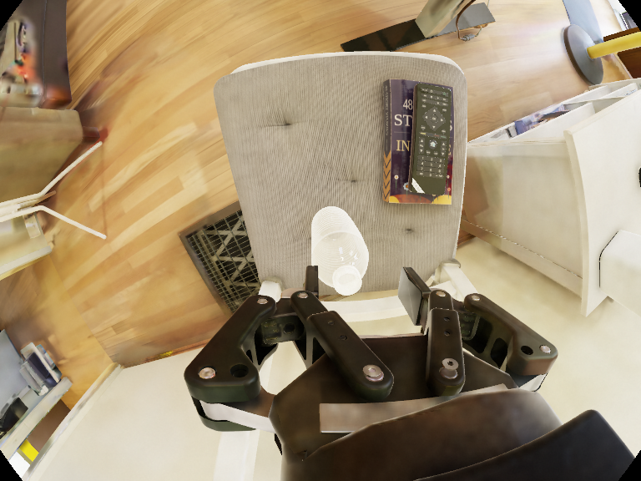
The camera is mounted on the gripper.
Range to the remote control at (425, 132) (centimeters)? Return JSON. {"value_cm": 33}
Give me the depth of the empty clear plastic bottle at (342, 240). In centimeters, please. Return JSON. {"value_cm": 27}
camera to the surface at (254, 227) distance pls
In centimeters, please. Return JSON. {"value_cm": 43}
What's the z-distance of the surface at (315, 16) from the camera (centimeters)? Return JSON. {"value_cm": 71}
Camera-to-surface at (88, 129) range (centimeters)? Return JSON. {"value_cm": 75}
the depth at the surface at (228, 304) (centimeters)? Return JSON. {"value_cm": 103}
